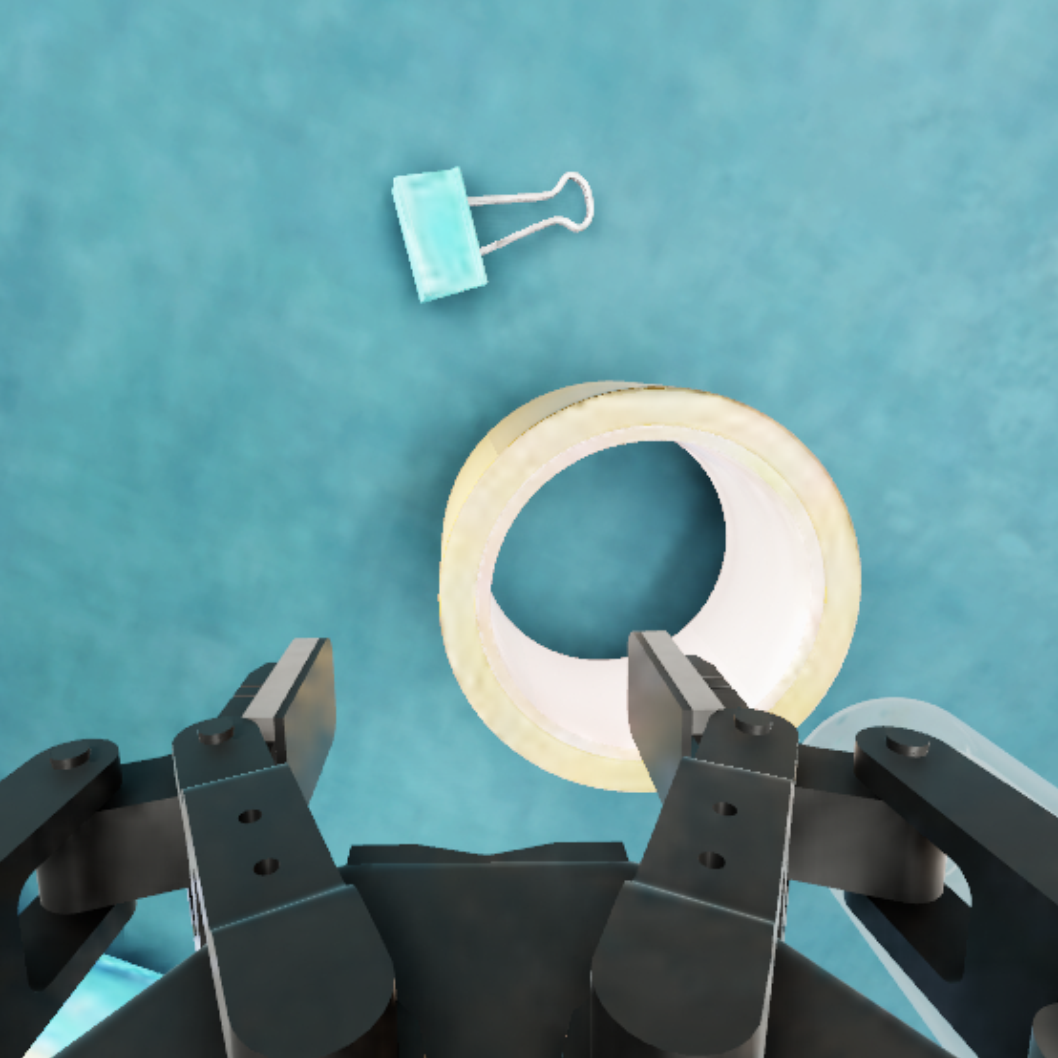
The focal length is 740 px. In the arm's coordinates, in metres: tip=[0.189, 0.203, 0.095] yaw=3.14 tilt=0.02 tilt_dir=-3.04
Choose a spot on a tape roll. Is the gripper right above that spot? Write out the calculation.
Tape roll: pixel (753, 625)
Where the gripper would land: (476, 634)
Error right in the picture ≈ 0.077 m
Error up in the picture ≈ -0.009 m
Picture right, in the arm's axes = (cos(yaw), sin(yaw)) = (cos(3.14), sin(3.14)) = (-1.000, 0.002)
Picture up, in the arm's axes = (-sin(yaw), cos(yaw)) = (-0.002, -1.000)
Move = error right · picture right + error up · picture up = 0.077 · (-1.000, 0.002) + (-0.009) · (-0.002, -1.000) = (-0.077, 0.009) m
Target = tip + move = (0.189, 0.203) + (-0.077, 0.009) = (0.112, 0.212) m
Length of the move = √((-0.077)² + 0.009²) = 0.078 m
Lined up (within 0.02 m)? 0.078 ≥ 0.02, so no
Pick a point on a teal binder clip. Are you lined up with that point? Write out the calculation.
Teal binder clip: pixel (451, 254)
Where the gripper would land: (476, 634)
Error right in the picture ≈ -0.003 m
Error up in the picture ≈ 0.093 m
Picture right, in the arm's axes = (cos(yaw), sin(yaw)) = (cos(3.14), sin(3.14)) = (-1.000, 0.002)
Picture up, in the arm's axes = (-sin(yaw), cos(yaw)) = (-0.002, -1.000)
Move = error right · picture right + error up · picture up = -0.003 · (-1.000, 0.002) + 0.093 · (-0.002, -1.000) = (0.003, -0.093) m
Target = tip + move = (0.189, 0.203) + (0.003, -0.093) = (0.192, 0.110) m
Length of the move = √(0.003² + (-0.093)²) = 0.093 m
Lined up (within 0.02 m)? 0.093 ≥ 0.02, so no
